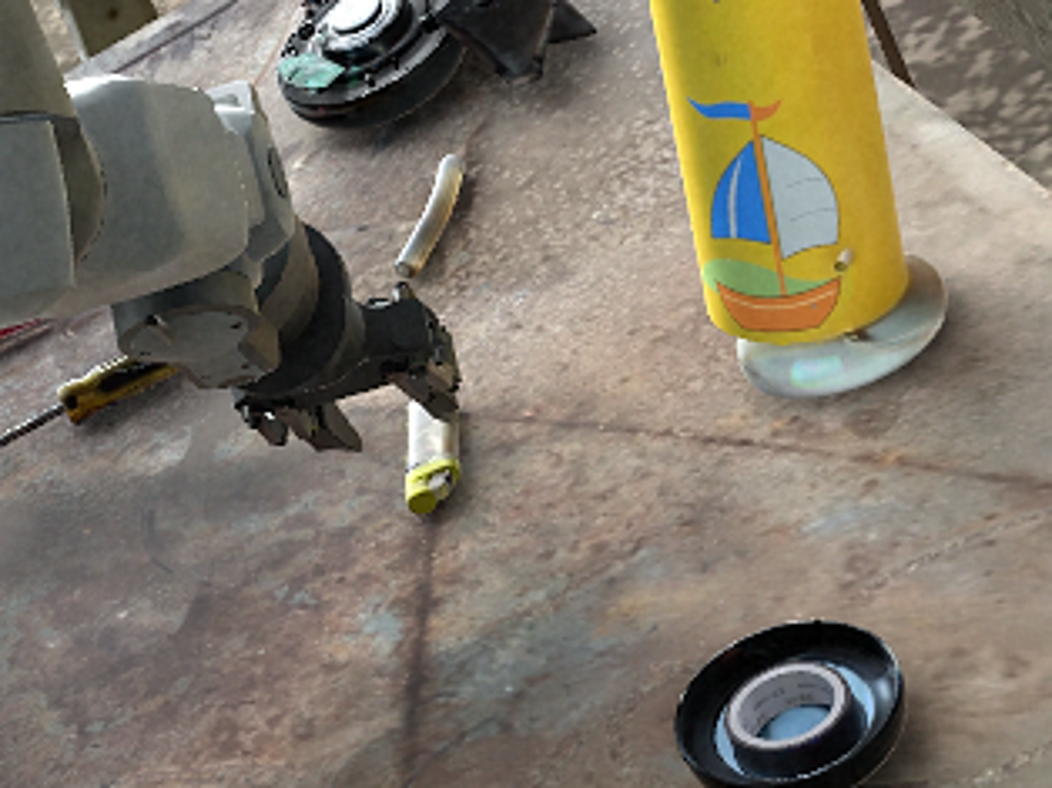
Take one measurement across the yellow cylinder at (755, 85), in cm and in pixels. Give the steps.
Physical size ≈ 9.1 cm
Edges: (670, 106), (870, 58)
Size in pixels = √((870 - 670)² + (106 - 58)²) = 206 px
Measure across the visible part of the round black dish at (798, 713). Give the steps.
Physical size ≈ 9.6 cm
Edges: (683, 759), (900, 673)
Size in pixels = √((900 - 683)² + (759 - 673)²) = 233 px
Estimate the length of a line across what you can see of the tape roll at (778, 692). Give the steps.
Physical size ≈ 5.4 cm
Edges: (730, 747), (850, 693)
Size in pixels = √((850 - 730)² + (747 - 693)²) = 132 px
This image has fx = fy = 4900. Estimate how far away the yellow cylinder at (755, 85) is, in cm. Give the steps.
Distance from the camera = focal length · physical size / size in pixels = 4900 · 9.1 / 206 = 216.5 cm
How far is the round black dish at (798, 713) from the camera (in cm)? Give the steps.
Distance from the camera = focal length · physical size / size in pixels = 4900 · 9.6 / 233 = 201.9 cm
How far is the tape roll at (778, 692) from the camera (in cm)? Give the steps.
Distance from the camera = focal length · physical size / size in pixels = 4900 · 5.4 / 132 = 200.5 cm
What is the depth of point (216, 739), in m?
2.165
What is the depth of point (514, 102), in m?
2.505
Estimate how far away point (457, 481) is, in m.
2.258
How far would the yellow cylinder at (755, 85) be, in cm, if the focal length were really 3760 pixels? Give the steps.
Distance from the camera = focal length · physical size / size in pixels = 3760 · 9.1 / 206 = 166.1 cm
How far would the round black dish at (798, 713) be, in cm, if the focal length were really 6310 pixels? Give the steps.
Distance from the camera = focal length · physical size / size in pixels = 6310 · 9.6 / 233 = 260.0 cm
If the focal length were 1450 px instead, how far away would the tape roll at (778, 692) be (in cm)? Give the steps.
Distance from the camera = focal length · physical size / size in pixels = 1450 · 5.4 / 132 = 59.3 cm
